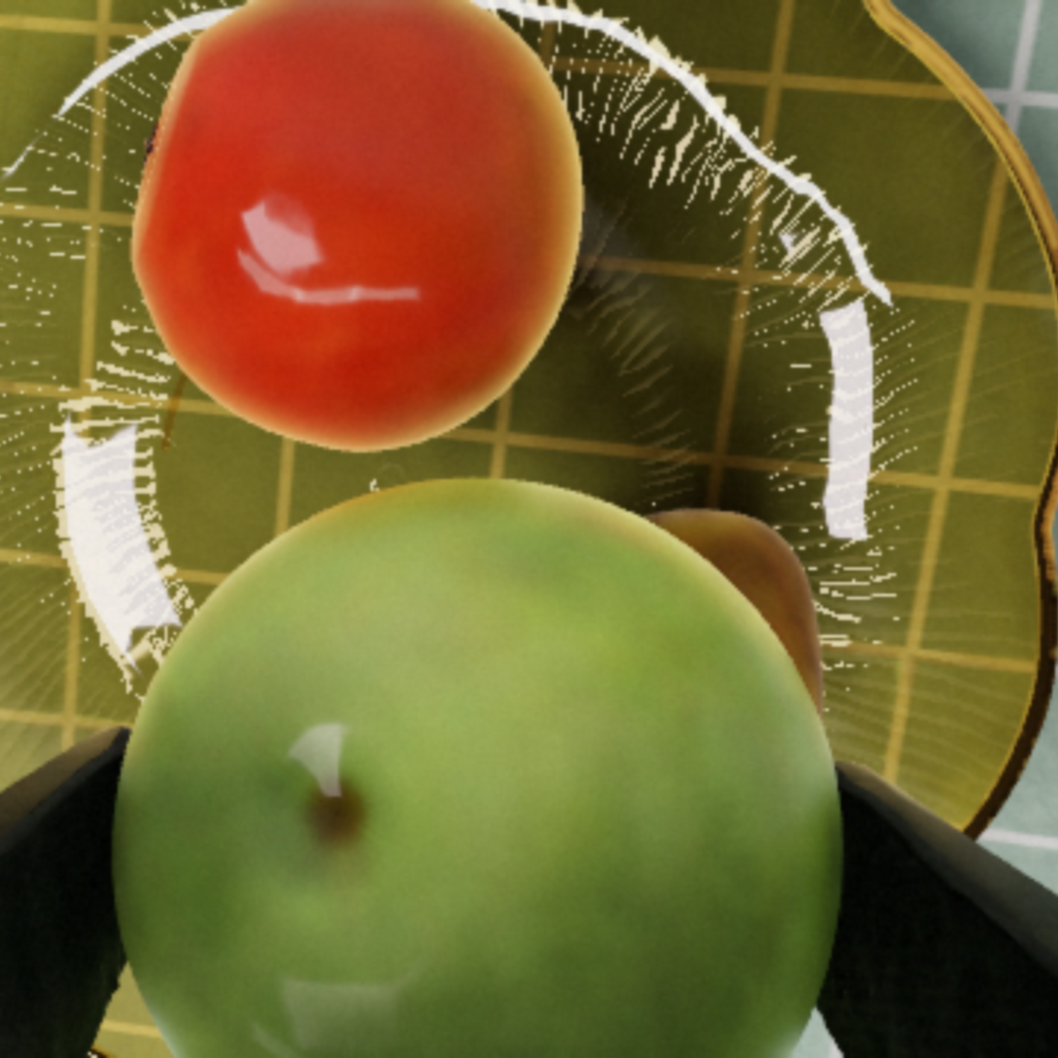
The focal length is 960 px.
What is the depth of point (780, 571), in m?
0.167
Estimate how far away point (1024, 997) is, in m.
0.073
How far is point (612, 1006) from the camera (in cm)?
7.4
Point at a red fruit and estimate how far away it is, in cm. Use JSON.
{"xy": [304, 268], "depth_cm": 13.1}
